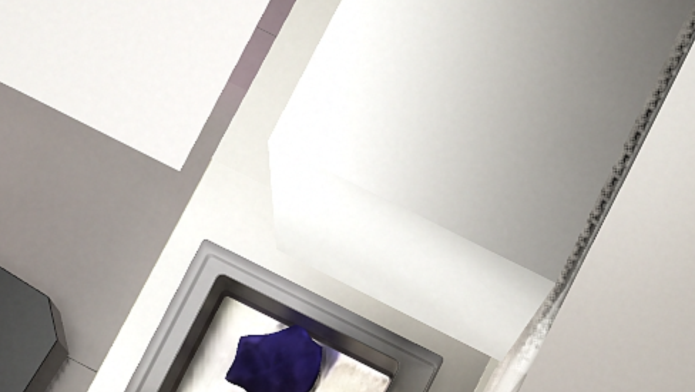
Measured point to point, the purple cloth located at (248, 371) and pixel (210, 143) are 2.8 ft apart.
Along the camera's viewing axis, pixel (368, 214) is 8.2 ft out.
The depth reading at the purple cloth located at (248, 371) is 13.0 ft.
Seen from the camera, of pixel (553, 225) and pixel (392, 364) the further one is pixel (392, 364).
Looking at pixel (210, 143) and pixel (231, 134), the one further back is pixel (210, 143).
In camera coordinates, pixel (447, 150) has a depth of 7.8 ft.
